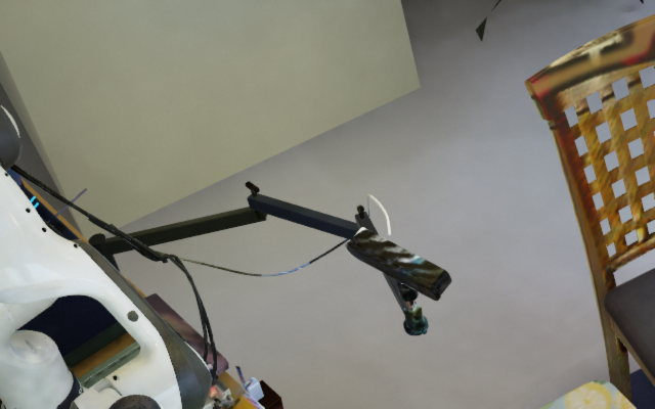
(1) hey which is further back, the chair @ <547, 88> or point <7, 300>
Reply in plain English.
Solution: It would be the chair @ <547, 88>.
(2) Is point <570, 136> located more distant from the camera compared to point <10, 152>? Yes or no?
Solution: Yes
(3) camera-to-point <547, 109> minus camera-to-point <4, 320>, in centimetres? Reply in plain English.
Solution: My estimate is 57 centimeters.
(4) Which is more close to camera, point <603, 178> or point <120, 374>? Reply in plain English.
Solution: That's point <120, 374>.
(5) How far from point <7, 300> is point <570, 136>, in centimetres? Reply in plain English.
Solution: Approximately 127 centimeters.
